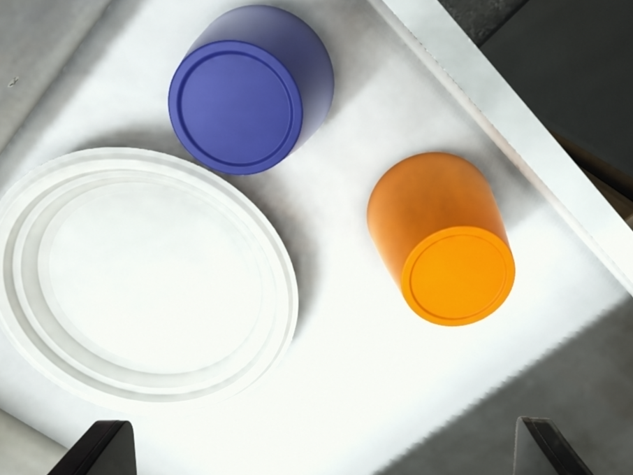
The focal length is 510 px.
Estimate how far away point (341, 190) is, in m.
0.29
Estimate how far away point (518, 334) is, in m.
0.34
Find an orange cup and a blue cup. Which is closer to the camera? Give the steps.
Orange cup: at (456, 219), depth ≈ 22.3 cm
Blue cup: at (265, 73), depth ≈ 19.3 cm
Compare the depths: 19.3 < 22.3
Answer: blue cup
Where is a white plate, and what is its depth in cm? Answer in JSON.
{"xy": [152, 249], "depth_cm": 29.4}
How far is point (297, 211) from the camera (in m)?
0.30
